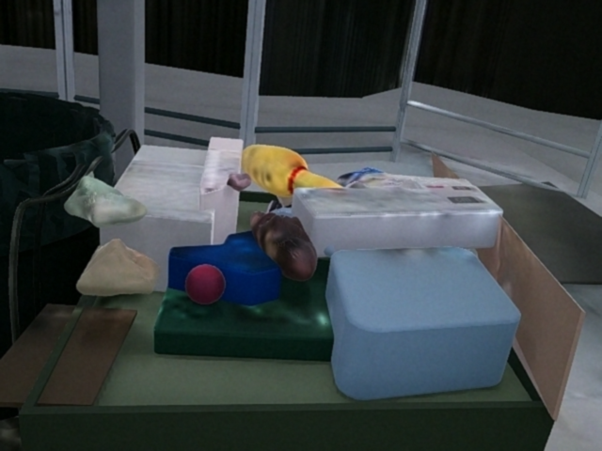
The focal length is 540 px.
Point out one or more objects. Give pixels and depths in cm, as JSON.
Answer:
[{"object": "red ball", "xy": [213, 283], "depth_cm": 31.2}, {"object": "light blue box", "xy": [403, 298], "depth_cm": 31.3}]

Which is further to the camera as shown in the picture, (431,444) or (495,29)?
(495,29)

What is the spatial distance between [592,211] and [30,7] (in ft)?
4.939

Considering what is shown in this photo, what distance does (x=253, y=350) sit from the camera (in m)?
0.320

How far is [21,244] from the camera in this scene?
1.251 ft

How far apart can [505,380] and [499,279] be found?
0.316 ft

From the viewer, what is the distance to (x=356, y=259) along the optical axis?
35.4cm

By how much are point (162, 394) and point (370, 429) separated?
0.112m

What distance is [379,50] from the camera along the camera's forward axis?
1449 mm

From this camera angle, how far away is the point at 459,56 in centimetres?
145.5

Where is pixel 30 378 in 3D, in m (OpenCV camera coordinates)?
(-0.139, 0.078, 0.277)

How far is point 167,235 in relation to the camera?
0.365 metres

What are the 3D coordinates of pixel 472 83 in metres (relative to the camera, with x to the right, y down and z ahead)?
(0.465, -0.386, 1.465)

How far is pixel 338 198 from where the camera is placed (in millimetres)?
393

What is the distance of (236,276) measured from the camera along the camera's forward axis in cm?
33.7

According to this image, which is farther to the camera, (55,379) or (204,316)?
(204,316)

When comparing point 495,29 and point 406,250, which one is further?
point 495,29

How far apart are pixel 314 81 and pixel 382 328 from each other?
1184mm
